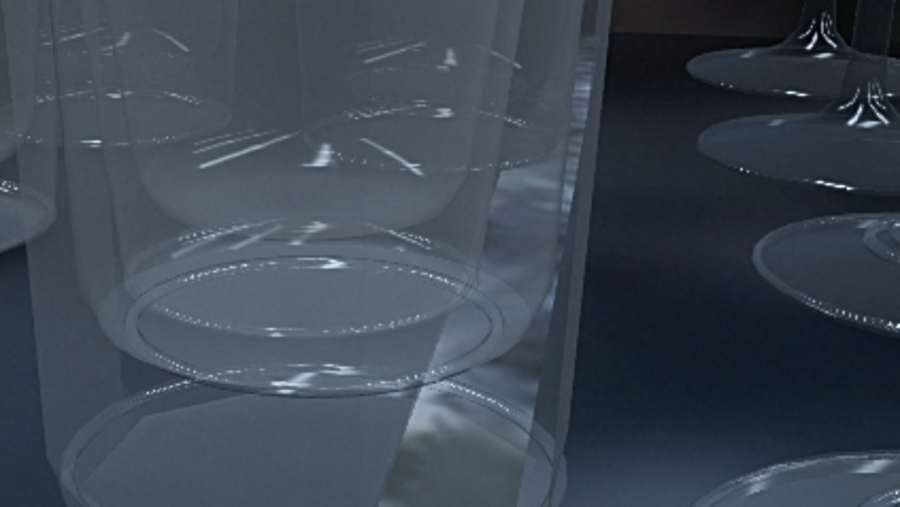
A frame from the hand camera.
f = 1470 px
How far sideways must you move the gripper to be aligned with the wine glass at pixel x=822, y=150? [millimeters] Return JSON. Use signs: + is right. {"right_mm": 104}
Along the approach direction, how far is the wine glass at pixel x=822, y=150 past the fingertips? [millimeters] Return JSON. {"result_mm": 178}
